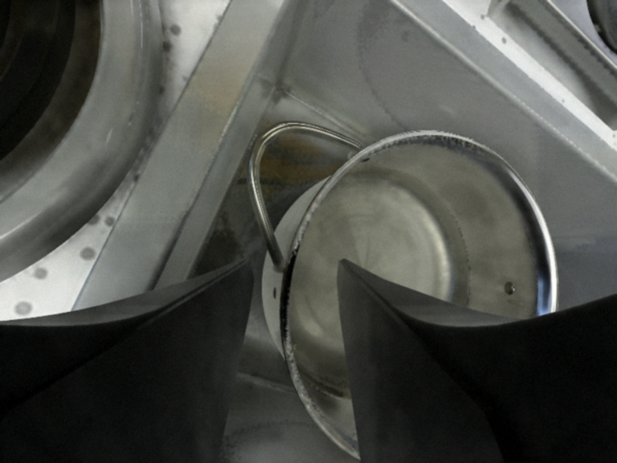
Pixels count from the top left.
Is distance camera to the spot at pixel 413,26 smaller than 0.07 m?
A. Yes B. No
B
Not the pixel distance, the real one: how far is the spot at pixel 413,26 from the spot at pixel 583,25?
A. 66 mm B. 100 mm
A
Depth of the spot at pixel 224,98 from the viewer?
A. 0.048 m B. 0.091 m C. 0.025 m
B
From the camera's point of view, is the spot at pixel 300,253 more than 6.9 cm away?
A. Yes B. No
A
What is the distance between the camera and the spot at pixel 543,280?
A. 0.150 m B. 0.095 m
A
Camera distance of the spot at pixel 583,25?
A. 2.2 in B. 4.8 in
B
